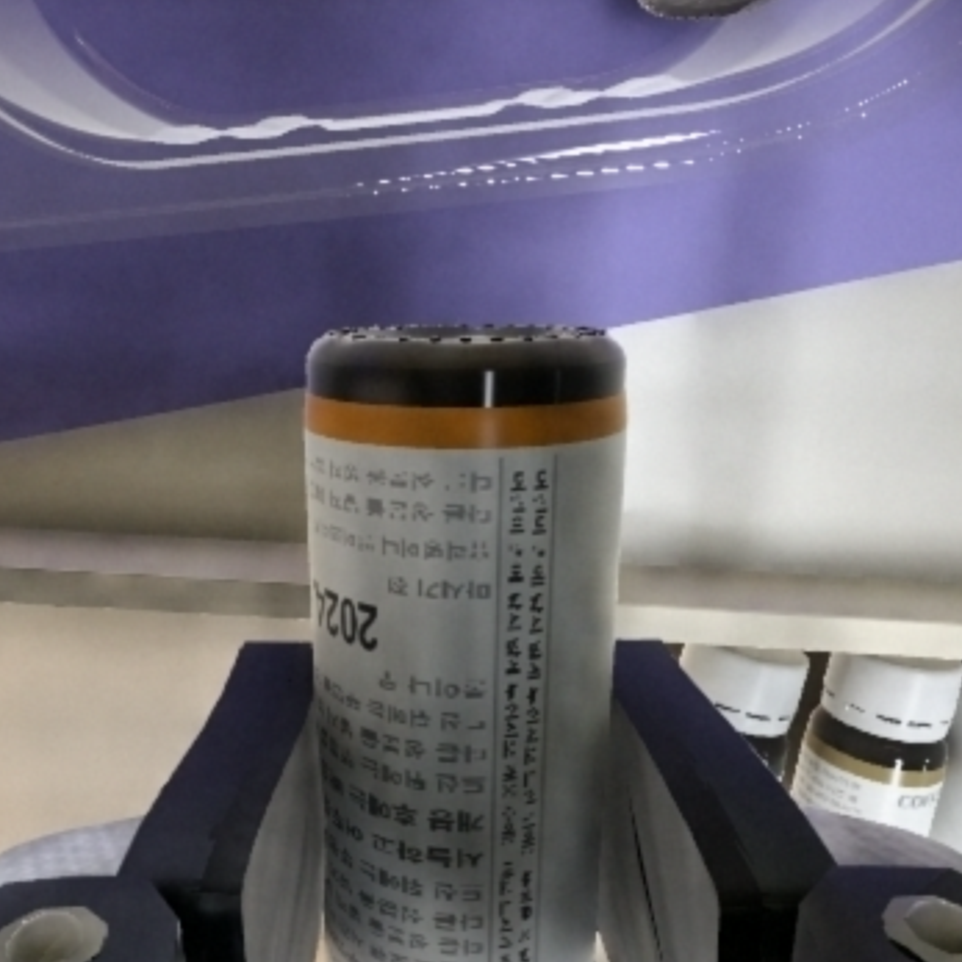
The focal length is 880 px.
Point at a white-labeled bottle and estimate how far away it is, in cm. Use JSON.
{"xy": [528, 475], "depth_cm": 5.5}
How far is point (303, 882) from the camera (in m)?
0.062
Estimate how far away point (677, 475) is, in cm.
16.7
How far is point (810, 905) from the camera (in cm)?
4.1
